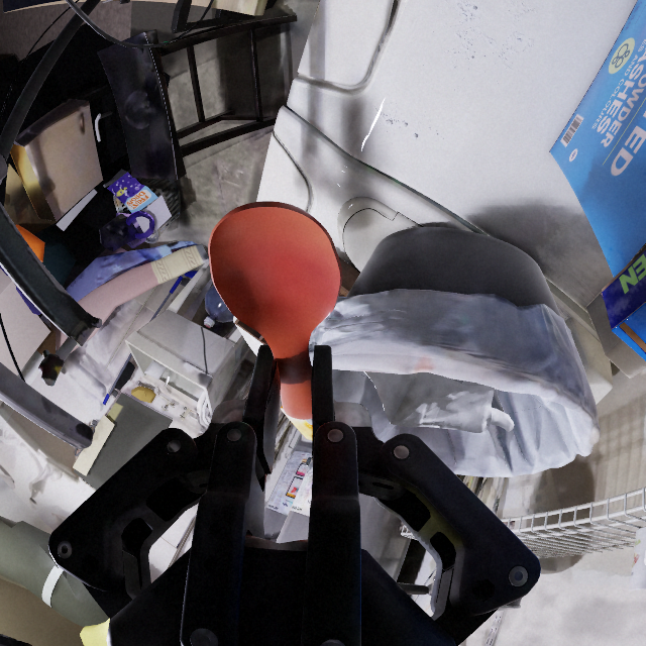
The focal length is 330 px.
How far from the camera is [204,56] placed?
1064 millimetres

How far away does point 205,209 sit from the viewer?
183.3cm

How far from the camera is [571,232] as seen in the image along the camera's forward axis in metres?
0.330

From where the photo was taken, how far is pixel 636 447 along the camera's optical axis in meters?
0.422

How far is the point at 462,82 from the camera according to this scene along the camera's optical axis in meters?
0.264

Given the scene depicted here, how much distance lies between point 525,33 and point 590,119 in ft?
0.373

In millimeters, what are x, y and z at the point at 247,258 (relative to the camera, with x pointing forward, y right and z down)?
(80, -19, -16)

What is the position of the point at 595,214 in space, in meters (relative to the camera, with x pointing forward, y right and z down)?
(0.165, 0.194, -0.077)

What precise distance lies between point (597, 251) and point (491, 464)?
1.042ft

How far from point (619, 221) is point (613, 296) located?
2.55 inches

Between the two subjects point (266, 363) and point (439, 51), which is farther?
point (439, 51)

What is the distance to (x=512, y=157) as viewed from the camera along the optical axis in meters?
0.304

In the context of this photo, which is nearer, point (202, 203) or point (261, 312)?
point (261, 312)

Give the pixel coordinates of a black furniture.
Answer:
(157, 142)

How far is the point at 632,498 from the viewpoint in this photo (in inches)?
14.49

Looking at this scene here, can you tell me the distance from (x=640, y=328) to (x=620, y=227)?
2.96 inches

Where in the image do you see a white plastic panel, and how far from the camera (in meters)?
[356,232], 0.458 meters

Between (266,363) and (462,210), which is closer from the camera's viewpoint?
(266,363)

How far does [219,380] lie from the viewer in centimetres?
174.3
